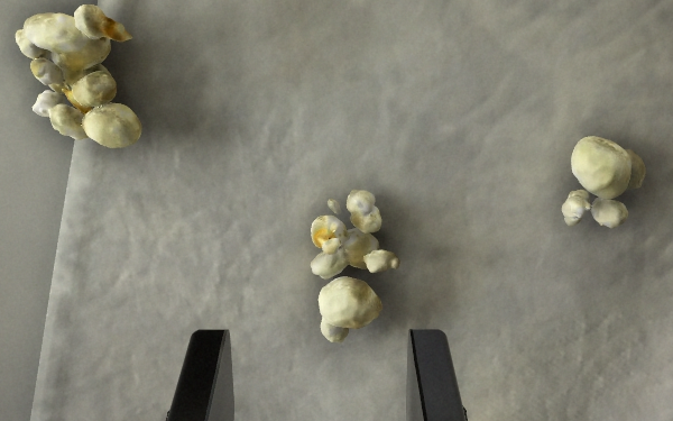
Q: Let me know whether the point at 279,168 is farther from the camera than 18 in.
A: No
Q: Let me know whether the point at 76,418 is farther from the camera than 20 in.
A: No
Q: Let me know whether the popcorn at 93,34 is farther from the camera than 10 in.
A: No
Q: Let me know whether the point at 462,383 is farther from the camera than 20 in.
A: No
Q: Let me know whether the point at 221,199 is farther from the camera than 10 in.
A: No
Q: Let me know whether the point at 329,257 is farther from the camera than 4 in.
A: Yes
